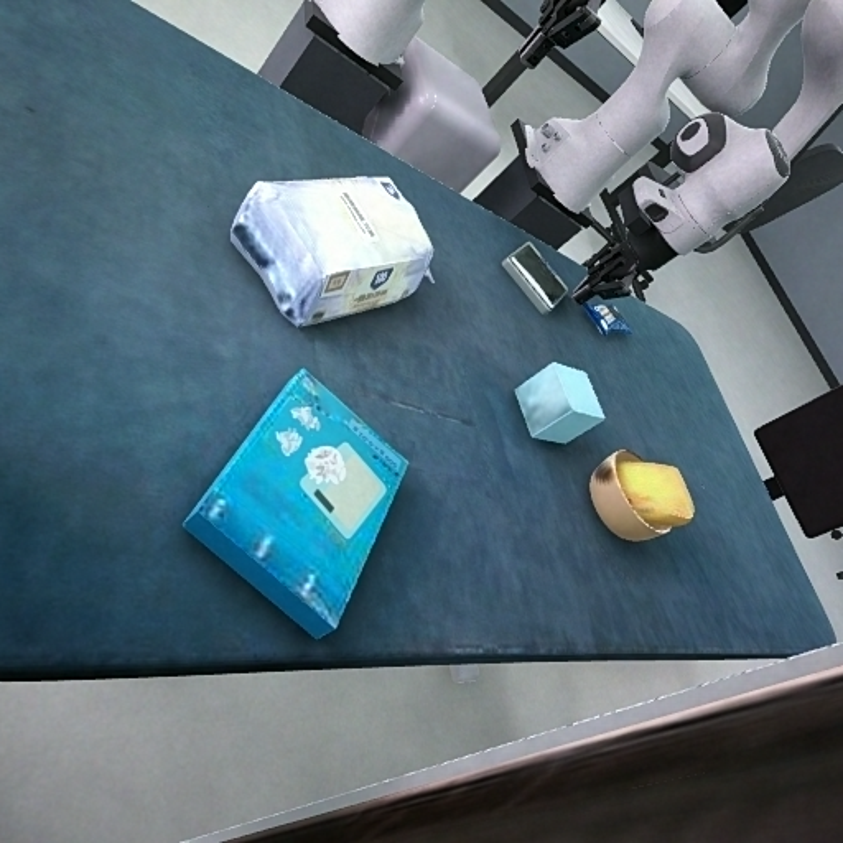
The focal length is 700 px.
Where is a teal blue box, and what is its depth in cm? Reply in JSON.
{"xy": [335, 470], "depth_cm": 58.2}
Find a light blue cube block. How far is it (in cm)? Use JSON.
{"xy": [568, 409], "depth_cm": 83.3}
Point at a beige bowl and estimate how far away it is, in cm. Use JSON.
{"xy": [619, 521], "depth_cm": 85.3}
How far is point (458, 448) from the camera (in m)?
0.756
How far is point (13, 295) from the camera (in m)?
0.496
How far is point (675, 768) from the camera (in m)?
0.380
